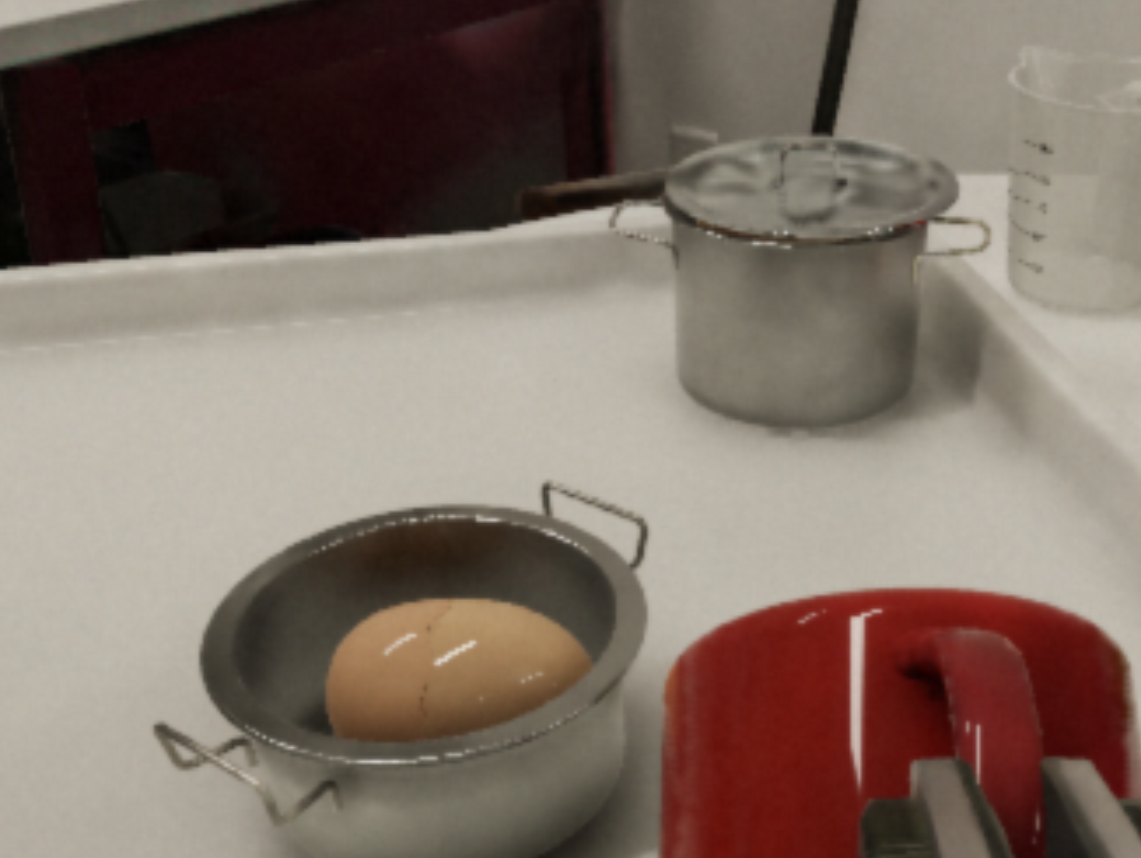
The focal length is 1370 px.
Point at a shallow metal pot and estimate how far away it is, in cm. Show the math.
Position in the image: (474, 789)
Opposite edges: (164, 747), (636, 655)
Apparent size = √((636 - 164)² + (747 - 655)²) = 481 px
Real size ≈ 9.8 cm
Depth = focal length · real size / apparent size = 1370 · 9.8 / 481 = 27.9 cm
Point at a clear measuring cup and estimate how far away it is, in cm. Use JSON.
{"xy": [1132, 145], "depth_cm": 52.0}
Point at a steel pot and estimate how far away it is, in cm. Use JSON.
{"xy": [747, 302], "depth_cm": 45.4}
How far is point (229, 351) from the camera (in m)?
0.530
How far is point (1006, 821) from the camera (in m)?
0.157
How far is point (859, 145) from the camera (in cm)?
50.7
